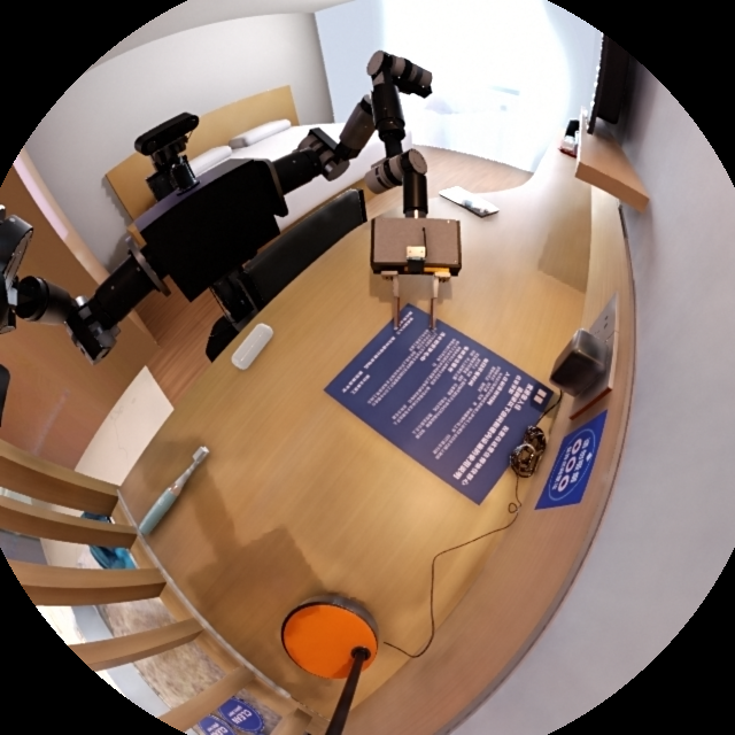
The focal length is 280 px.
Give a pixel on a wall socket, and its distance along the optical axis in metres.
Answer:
[608,335], 0.252 metres

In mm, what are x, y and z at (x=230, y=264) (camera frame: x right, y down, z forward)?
(-377, -282, 676)

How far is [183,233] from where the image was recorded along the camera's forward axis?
1.699 ft

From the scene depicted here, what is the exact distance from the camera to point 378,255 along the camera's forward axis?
413 millimetres

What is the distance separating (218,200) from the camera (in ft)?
1.758

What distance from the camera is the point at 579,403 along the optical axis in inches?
10.47

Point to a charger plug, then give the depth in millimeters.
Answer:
(572, 379), 265 millimeters

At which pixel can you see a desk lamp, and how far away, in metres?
[337, 645], 0.188 metres

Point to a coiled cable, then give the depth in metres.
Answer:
[542,445], 0.320 metres

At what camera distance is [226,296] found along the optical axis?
3.342 feet

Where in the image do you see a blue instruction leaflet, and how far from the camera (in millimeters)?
(434,400), 382 millimeters

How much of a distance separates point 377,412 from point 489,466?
0.554ft

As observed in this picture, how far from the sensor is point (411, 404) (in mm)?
382

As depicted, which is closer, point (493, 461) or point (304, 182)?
point (493, 461)

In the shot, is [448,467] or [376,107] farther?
[376,107]

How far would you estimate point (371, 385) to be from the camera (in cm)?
40.4

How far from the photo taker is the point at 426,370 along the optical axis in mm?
406

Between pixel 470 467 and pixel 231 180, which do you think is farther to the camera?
pixel 231 180

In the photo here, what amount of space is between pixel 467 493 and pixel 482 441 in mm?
72

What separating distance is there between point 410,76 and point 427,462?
31.28 inches

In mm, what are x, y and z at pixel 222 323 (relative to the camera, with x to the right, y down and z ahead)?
(-668, -203, 1169)

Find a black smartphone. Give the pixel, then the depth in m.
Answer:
(450, 195), 0.655 m

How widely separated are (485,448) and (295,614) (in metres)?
0.306
